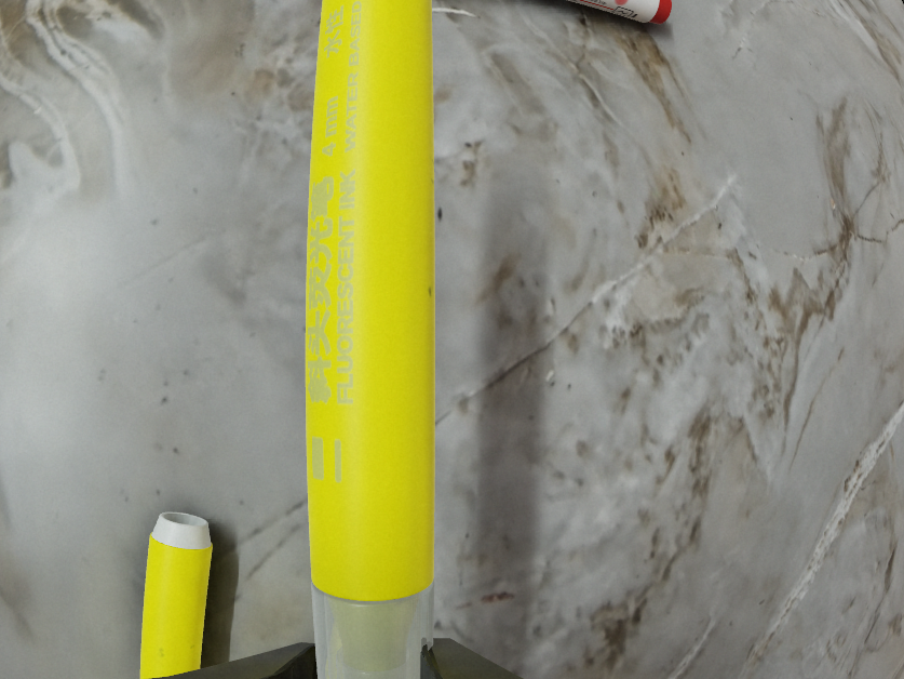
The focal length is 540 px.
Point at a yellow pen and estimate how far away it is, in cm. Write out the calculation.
Location: (345, 285)
Edge pixels: (306, 281), (435, 281)
Apparent span = 435 - 306 = 129 px
Physical span ≈ 1.4 cm
Distance = focal length × physical span / apparent span = 540 × 1.4 / 129 = 5.9 cm
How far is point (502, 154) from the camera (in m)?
0.145
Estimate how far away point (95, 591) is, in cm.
11.5
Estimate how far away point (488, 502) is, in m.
0.138
